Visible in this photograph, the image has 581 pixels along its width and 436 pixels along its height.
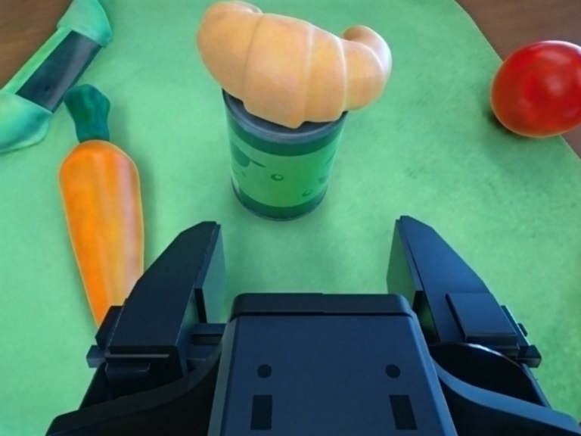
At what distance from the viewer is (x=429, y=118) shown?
0.221 metres

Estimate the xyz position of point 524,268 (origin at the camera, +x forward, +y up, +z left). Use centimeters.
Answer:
(18.7, -2.2, -10.3)

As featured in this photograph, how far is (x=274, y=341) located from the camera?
5.6 centimetres

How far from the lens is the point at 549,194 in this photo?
0.672ft

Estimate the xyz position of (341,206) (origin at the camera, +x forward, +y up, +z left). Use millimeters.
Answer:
(194, 5, -23)

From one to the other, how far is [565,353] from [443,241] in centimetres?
10.2

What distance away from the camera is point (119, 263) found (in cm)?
15.3

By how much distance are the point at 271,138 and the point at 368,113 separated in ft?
0.333

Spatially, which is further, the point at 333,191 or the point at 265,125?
the point at 333,191

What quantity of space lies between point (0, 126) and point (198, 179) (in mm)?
93

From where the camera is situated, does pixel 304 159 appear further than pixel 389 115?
No

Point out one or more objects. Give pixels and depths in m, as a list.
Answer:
- red round toy fruit [530,85]: 0.188 m
- curved toy food [272,66]: 0.115 m
- orange carrot [101,256]: 0.151 m

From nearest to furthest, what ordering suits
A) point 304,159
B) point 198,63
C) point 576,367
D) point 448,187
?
point 304,159, point 576,367, point 448,187, point 198,63

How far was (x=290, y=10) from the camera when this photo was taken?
25.1 centimetres

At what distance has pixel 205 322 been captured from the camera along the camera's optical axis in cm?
10.3

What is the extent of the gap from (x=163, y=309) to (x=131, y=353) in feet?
0.036

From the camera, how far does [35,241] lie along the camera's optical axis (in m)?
0.176

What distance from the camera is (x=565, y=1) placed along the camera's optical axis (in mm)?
276
